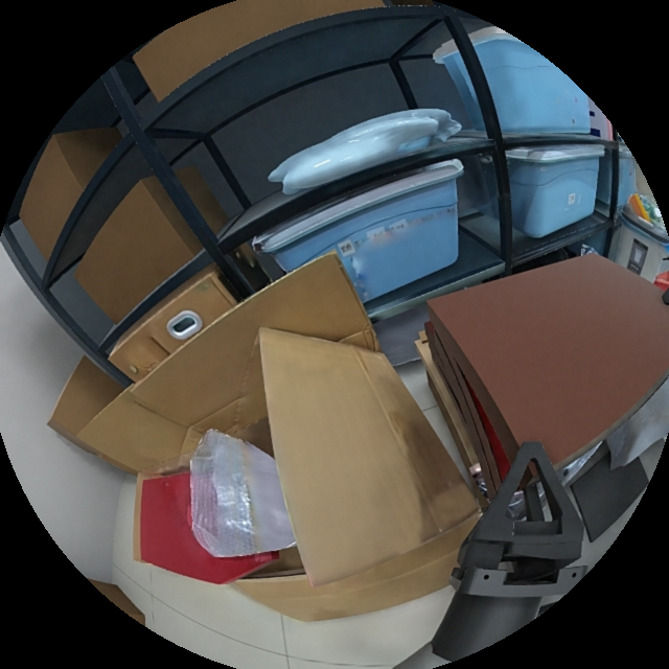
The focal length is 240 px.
Behind the brown lid seen at (531, 333), at a greater camera distance, sits the bag seen at (349, 152), by 5.3 inches.
Measured from the camera, the closer of the large cardboard carton seen at (275, 358) and the spot at (585, 301) is the spot at (585, 301).
The actual distance between the large cardboard carton seen at (275, 358) and the brown lid seen at (531, 333) is close to 14.4 inches.
